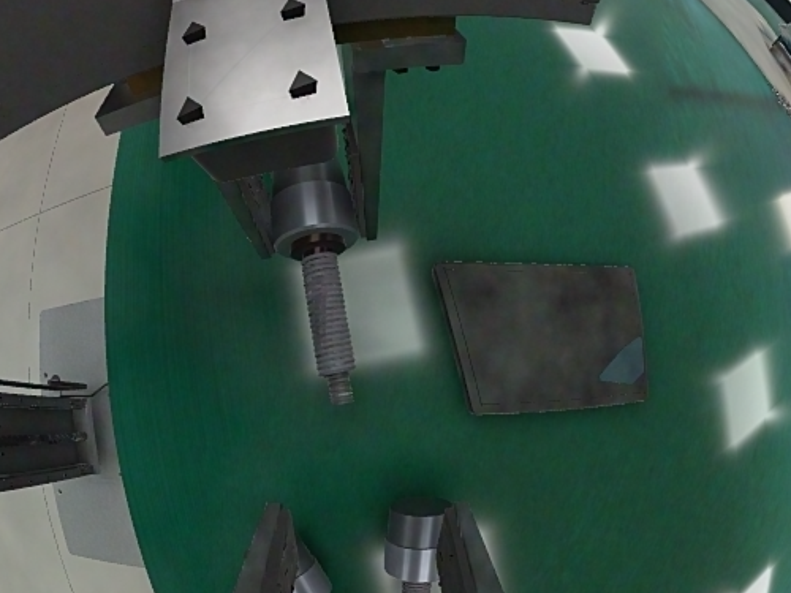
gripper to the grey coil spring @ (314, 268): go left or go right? left
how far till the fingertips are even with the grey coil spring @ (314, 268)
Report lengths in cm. ~6.0 centimeters
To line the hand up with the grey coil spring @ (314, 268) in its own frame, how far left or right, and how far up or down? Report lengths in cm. left by 1.8 centimeters; up by 6.2 centimeters
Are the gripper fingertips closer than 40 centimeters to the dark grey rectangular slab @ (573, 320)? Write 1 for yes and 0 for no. 1
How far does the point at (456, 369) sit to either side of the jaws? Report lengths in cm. right by 4.5 centimeters
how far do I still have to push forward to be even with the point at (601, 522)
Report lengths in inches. ~1.9 inches
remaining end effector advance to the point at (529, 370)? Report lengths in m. ~0.087 meters
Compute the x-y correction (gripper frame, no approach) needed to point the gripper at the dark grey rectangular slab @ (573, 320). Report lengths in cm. right by 10.9 centimeters; up by 2.7 centimeters
